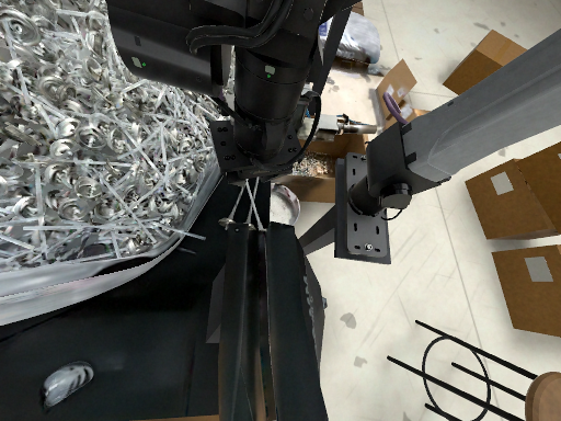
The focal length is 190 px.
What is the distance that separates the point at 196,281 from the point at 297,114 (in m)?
0.434

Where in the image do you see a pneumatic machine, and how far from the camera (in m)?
[323,132], 0.563 m

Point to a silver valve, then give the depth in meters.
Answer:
(60,90), 0.243 meters

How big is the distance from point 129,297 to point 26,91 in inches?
11.16

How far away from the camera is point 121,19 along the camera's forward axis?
114mm

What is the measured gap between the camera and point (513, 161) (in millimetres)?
1303

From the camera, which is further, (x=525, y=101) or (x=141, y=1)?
(x=525, y=101)

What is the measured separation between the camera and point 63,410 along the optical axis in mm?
240

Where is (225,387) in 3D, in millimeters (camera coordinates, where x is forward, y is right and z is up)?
(152, -43, -138)

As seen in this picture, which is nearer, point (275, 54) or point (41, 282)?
point (275, 54)

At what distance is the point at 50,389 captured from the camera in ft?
0.744

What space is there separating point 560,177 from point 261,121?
6.154 feet

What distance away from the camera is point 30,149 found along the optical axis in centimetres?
25.3

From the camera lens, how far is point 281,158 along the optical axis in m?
0.227

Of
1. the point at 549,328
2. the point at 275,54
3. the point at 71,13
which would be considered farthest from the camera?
the point at 549,328

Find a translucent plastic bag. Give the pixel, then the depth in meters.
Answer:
[52, 283], 0.206 meters

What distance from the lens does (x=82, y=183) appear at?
25.3 centimetres

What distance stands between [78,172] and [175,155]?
12.9 cm

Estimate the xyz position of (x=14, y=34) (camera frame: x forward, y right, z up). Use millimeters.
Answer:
(218, -299, 198)

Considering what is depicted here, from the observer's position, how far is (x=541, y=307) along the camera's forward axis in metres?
1.136
